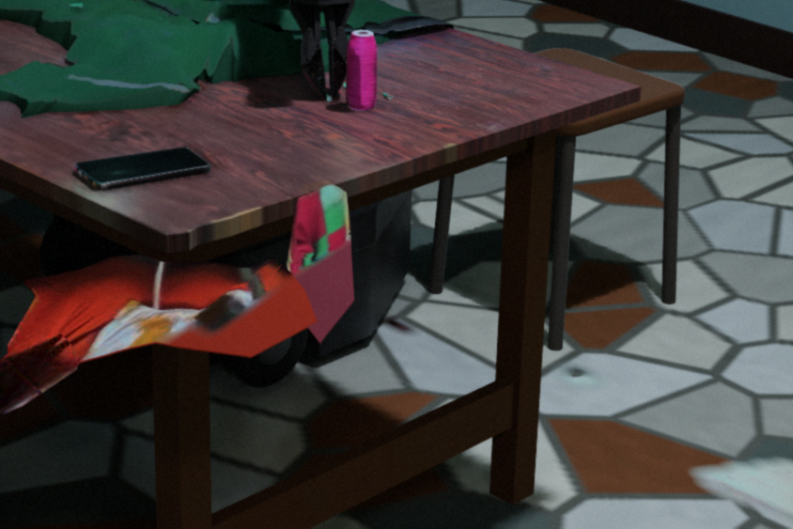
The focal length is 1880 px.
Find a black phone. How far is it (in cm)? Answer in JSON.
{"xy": [165, 166], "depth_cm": 229.6}
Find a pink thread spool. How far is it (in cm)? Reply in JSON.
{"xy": [356, 96], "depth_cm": 253.7}
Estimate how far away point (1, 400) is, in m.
1.75
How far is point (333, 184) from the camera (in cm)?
229.3
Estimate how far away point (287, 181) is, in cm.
229.6
